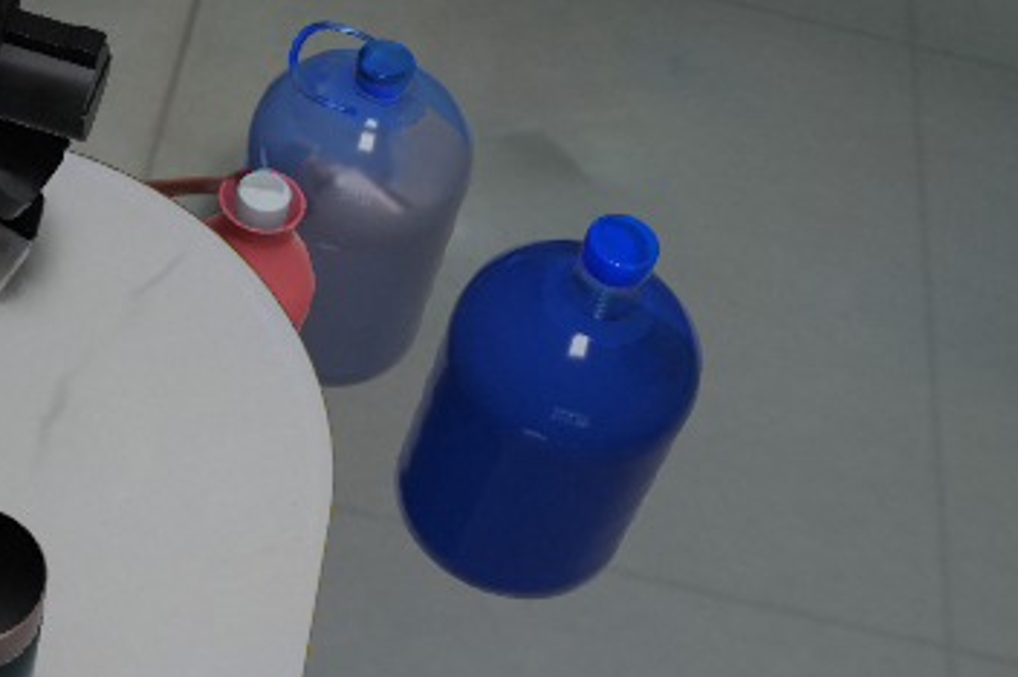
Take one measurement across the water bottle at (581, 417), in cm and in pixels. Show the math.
Actual size ≈ 20.5 cm
Edges: (439, 341), (664, 462)
Apparent size = sqrt((664 - 439)^2 + (462 - 341)^2) = 255 px
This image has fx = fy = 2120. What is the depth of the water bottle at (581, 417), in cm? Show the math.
Distance = focal length * actual size / apparent size = 2120 * 20.5 / 255 = 170.4 cm
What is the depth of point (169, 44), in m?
2.19
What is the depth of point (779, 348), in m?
2.07
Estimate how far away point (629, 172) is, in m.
2.19
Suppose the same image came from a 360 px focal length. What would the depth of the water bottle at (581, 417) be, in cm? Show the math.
Distance = focal length * actual size / apparent size = 360 * 20.5 / 255 = 28.9 cm
